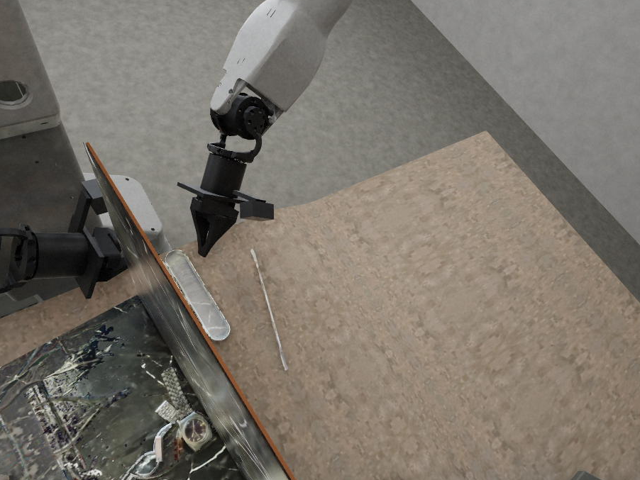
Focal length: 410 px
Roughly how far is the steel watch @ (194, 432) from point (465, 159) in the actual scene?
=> Straight line: 82.4 cm.
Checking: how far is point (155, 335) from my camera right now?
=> It's about 59.9 cm away.
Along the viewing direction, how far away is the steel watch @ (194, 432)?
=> I'd estimate 54.4 cm.
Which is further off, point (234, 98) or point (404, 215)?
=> Point (404, 215) is farther.
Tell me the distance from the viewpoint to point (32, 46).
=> 33.1 cm.
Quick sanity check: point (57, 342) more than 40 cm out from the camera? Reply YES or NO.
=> YES
